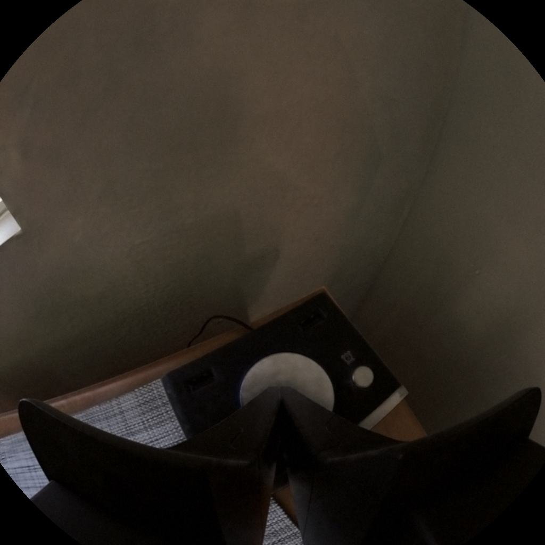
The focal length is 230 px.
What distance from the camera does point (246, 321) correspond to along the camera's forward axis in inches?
13.56

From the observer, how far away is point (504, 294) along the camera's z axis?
0.680 feet

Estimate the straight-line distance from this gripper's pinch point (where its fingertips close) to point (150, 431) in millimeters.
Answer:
113

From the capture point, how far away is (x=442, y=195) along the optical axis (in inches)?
10.46

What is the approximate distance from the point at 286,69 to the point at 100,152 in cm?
13.0

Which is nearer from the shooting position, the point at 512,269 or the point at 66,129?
the point at 66,129

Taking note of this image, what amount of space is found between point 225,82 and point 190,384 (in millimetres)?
168

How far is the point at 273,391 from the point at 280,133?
16.5 centimetres

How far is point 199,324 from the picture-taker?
0.288m

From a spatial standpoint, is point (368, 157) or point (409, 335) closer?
point (368, 157)

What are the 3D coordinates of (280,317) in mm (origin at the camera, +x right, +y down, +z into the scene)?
(4, 22, 108)

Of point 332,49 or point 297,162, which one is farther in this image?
point 297,162

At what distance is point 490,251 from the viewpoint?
218 mm

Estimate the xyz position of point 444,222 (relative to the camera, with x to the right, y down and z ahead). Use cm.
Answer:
(26.8, -7.7, 28.1)

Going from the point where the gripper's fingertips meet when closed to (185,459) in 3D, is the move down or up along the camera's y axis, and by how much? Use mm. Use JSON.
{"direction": "up", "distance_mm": 34}

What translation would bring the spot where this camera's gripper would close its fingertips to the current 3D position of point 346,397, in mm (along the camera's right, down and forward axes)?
(29, 4, 4)

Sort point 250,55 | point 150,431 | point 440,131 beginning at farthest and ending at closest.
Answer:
1. point 440,131
2. point 150,431
3. point 250,55

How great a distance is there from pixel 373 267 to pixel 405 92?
13.55 inches

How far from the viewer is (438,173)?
25.6 cm

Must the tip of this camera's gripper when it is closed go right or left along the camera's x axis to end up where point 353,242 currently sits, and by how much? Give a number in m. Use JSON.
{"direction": "right", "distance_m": 0.117}

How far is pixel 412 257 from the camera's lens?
0.370 m

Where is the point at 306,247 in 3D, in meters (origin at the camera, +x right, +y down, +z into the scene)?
(0.042, -0.030, 0.276)

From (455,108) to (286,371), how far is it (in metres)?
0.361

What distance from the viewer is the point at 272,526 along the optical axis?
0.081 metres

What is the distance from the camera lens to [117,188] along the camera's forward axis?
4.77 inches

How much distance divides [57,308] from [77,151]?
154 mm

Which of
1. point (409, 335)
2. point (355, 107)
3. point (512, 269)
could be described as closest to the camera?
point (355, 107)
